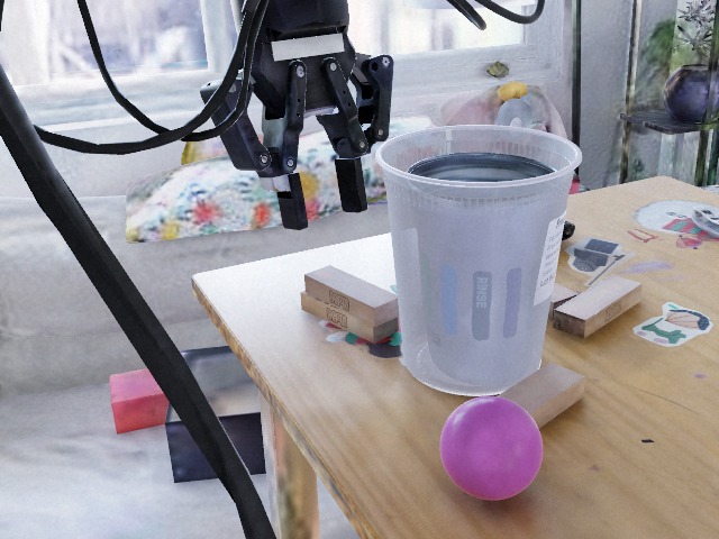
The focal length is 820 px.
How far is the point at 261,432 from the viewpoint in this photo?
132.1 centimetres

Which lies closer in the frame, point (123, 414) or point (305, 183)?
point (123, 414)

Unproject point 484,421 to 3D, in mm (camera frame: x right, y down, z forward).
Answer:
(58, 71, 383)

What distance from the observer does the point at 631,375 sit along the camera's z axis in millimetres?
503

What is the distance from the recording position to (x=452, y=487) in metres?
0.413

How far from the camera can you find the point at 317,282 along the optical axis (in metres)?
0.579

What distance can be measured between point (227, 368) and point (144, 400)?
0.558 feet

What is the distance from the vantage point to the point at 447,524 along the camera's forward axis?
1.275 feet

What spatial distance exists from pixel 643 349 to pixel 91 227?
0.473 meters

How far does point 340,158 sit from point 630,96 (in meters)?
1.880

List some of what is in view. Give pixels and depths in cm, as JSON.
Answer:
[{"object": "light wooden block", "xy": [619, 294], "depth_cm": 57.2}, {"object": "pink toy ball", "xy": [474, 449], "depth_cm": 37.9}, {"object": "potted plant", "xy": [677, 91], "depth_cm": 213.6}, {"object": "white translucent plastic tub", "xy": [490, 257], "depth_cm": 43.9}]

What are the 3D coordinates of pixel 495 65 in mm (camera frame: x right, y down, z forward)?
(366, -547, 2200)

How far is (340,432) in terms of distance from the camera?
1.509 ft

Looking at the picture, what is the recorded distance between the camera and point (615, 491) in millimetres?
406

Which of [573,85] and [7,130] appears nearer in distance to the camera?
[7,130]

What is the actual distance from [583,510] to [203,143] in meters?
1.641

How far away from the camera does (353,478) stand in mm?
423

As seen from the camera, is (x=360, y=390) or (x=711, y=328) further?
(x=711, y=328)
